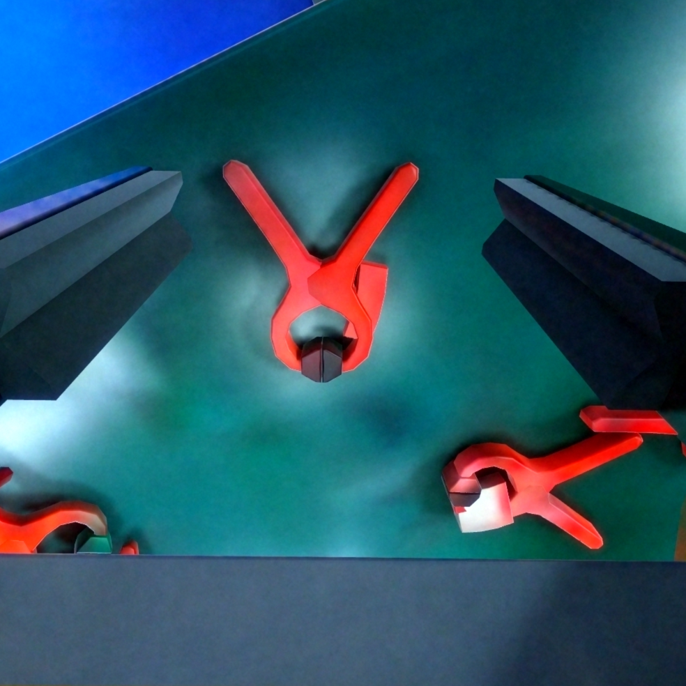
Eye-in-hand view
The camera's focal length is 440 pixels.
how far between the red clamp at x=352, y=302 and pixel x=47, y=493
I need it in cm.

19.1 cm.

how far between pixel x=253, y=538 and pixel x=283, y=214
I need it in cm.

17.4 cm.

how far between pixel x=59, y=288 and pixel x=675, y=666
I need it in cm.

8.0 cm.

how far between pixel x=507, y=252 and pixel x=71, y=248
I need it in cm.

9.1 cm.

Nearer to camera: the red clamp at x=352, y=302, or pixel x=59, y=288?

Pixel x=59, y=288.

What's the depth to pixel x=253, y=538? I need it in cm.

24.2 cm.

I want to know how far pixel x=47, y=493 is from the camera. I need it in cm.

22.8 cm.

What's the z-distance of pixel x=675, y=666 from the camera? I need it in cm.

1.7 cm.

